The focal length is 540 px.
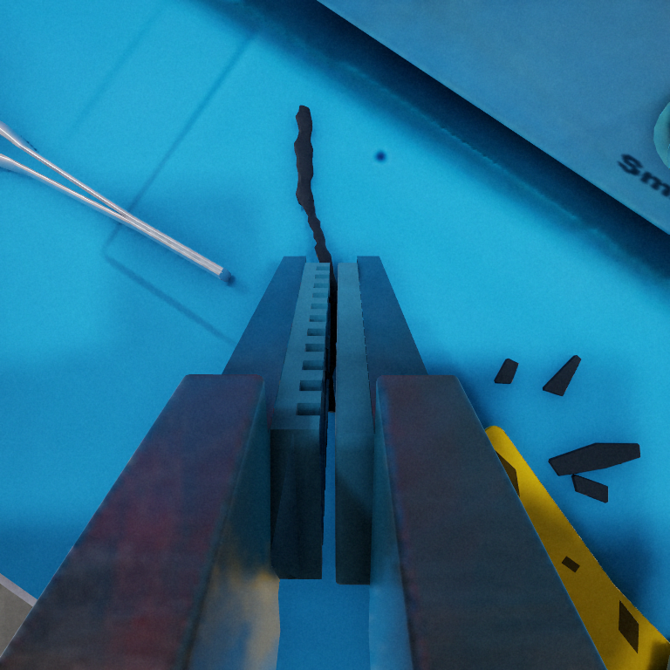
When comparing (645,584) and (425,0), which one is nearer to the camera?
(425,0)

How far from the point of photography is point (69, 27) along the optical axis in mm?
111

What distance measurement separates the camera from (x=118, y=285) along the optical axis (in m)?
0.11

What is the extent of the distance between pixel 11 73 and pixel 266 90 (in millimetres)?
52

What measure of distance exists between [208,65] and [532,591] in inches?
4.50

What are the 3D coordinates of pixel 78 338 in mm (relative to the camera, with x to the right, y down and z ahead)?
(-50, 1, 106)

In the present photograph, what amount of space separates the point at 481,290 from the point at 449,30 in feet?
0.15

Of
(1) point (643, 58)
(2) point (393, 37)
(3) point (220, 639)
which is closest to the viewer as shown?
(3) point (220, 639)

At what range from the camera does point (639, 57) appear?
0.213ft

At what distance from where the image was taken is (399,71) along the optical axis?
0.11m

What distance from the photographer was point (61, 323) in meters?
0.11

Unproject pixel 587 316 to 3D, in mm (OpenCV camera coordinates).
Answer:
(49, -4, 106)

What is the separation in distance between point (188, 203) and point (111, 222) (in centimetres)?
1.6

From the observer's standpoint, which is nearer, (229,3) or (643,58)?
(643,58)

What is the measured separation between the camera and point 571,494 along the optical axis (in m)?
0.10

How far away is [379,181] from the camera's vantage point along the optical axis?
0.11m

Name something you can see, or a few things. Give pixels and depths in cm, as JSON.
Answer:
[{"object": "silver tweezers", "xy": [14, 166], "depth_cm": 10.2}]

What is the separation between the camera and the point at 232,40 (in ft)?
0.36
